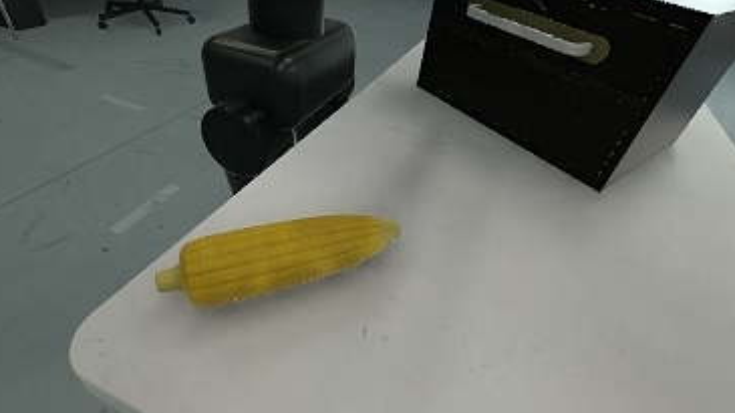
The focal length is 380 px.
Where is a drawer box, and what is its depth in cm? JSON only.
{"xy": [635, 71], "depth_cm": 40.9}
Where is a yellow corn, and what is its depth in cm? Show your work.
Pixel: (323, 242)
Opposite edges: (155, 283), (400, 229)
Apparent span = √((400 - 155)² + (283 - 229)²) = 251 px
Physical span ≈ 19.0 cm
Distance from the camera = focal length × physical span / apparent span = 380 × 19.0 / 251 = 28.8 cm
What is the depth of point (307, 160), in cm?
45.3
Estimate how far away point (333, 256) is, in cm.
29.7
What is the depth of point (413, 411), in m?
0.250
